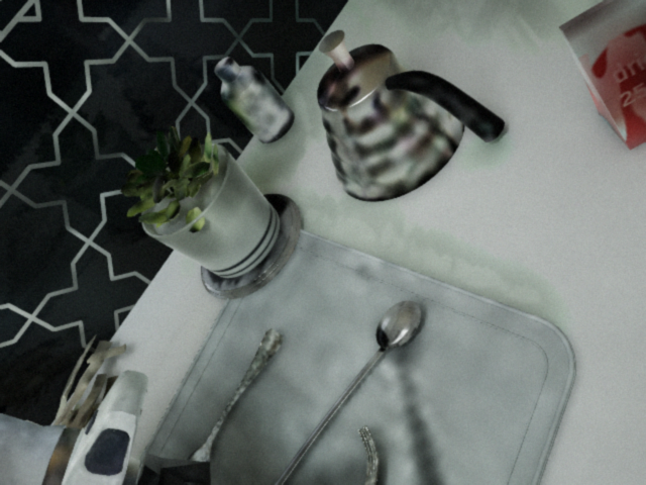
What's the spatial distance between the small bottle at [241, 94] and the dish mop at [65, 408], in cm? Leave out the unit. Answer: 42.0
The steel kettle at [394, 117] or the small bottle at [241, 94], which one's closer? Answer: steel kettle
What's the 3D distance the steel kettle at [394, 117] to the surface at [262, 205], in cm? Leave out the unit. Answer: 17.5
